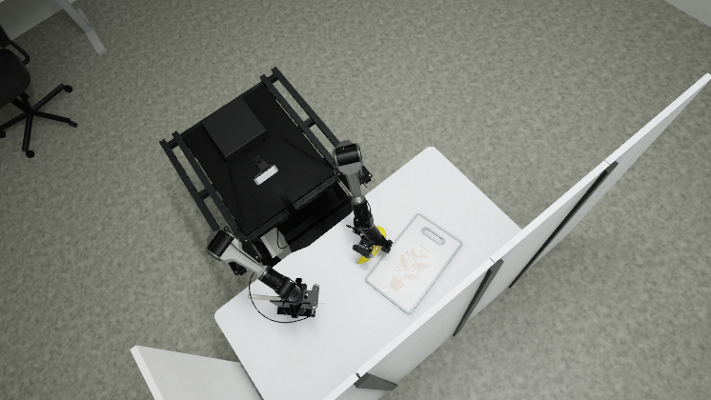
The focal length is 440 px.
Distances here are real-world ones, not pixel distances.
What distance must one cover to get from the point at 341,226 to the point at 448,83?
1.598 meters

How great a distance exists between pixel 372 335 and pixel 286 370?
355mm

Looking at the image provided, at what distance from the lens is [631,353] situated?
2224 millimetres

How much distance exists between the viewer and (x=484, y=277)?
1.179 metres

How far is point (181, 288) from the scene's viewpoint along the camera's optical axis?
2.688 metres

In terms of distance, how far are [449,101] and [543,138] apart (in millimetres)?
644

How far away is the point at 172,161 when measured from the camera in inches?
84.28

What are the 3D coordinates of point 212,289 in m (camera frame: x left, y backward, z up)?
(0.864, -2.659, -0.536)

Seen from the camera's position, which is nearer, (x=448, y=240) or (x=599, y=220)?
(x=448, y=240)

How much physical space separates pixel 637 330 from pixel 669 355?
17.3cm

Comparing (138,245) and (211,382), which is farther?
(138,245)

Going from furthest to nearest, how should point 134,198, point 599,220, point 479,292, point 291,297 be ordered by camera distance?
point 134,198 → point 599,220 → point 291,297 → point 479,292

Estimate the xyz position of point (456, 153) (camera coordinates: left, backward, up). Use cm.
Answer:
(-63.6, -280.0, 29.3)

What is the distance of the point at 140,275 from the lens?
275.7 cm

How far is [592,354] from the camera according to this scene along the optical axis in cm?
224.6

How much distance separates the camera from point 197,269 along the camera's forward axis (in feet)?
8.934

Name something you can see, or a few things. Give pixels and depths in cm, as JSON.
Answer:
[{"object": "white cutting board", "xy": [407, 288], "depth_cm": 175.1}]

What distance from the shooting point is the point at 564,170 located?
2.659 m
